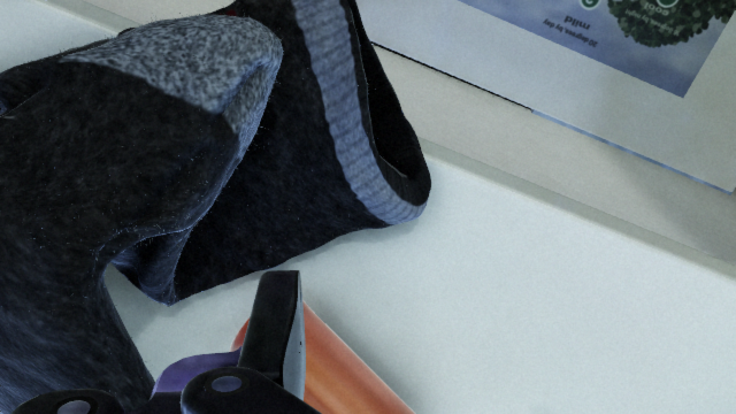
**The point at (296, 24) relative to the end effector axis, up/down, as seen from the wrist camera?
A. up 3.7 cm
B. down 3.7 cm**
A

**How much more forward travel do the fingers need to be level with the point at (598, 89)?
A. 19.1 cm
B. 26.8 cm
C. 37.6 cm**
B

**Determine the axial distance between the fingertips and the point at (654, 242).
A. 48.0 cm
B. 22.7 cm
C. 10.7 cm
D. 5.1 cm**
C

**If the jaws kept going straight ahead, would they pass within 5 cm of the point at (654, 242)?
A. Yes
B. No**
B

**The point at (598, 89), relative to the gripper: left side or right side?
A. right
B. left**
A

**Give the along-axis distance from the fingertip plane to the point at (296, 24).
A. 8.7 cm
B. 19.2 cm**
A

**The point at (296, 24) on the left side of the tool?
A. No
B. Yes**
B

